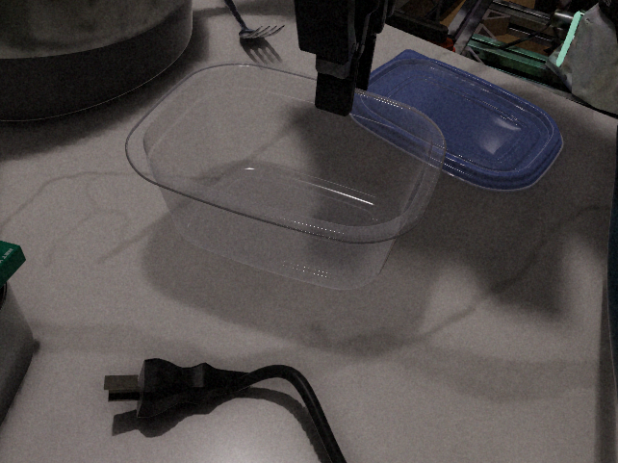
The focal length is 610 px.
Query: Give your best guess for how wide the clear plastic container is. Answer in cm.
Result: 15 cm
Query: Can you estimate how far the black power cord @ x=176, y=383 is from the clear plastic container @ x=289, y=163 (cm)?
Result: 17 cm
